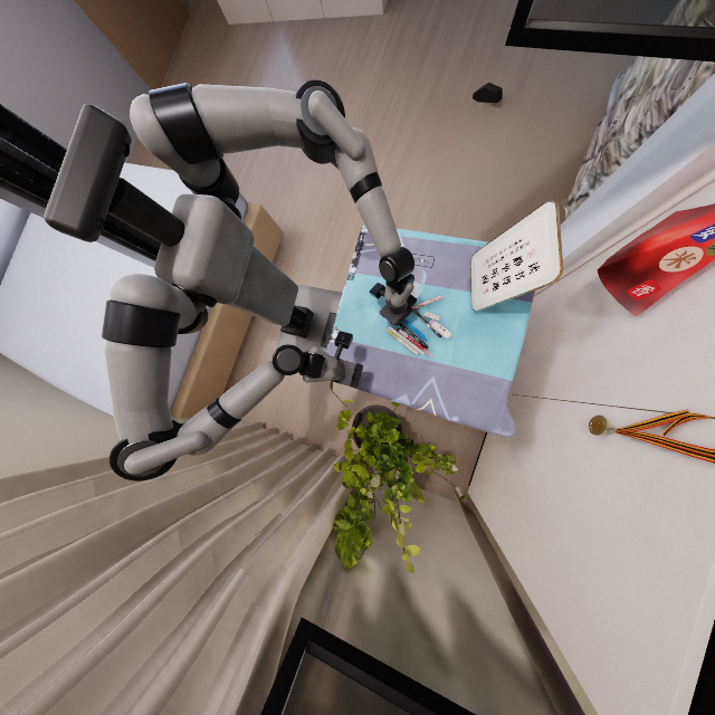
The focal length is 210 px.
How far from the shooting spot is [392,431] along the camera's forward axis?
785mm

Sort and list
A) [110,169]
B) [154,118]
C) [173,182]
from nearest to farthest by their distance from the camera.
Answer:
[110,169] → [154,118] → [173,182]

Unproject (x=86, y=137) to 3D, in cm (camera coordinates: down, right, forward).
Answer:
(-29.5, -36.4, 28.2)

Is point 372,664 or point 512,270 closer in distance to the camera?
point 372,664

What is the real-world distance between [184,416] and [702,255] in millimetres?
1963

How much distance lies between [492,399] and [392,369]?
31.9 centimetres

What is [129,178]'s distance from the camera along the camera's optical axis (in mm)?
1224

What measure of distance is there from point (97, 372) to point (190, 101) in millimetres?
1448

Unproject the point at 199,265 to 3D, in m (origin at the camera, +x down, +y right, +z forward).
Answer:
(-0.181, -0.311, 0.412)

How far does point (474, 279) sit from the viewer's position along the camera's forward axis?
2.252 feet

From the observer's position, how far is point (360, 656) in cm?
33.9

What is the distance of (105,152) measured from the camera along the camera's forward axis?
0.29 meters

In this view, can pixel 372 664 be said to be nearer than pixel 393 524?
Yes

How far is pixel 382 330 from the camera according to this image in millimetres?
750

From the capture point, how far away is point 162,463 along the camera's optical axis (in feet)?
1.14

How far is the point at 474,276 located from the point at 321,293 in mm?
796

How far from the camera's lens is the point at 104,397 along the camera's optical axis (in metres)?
1.08
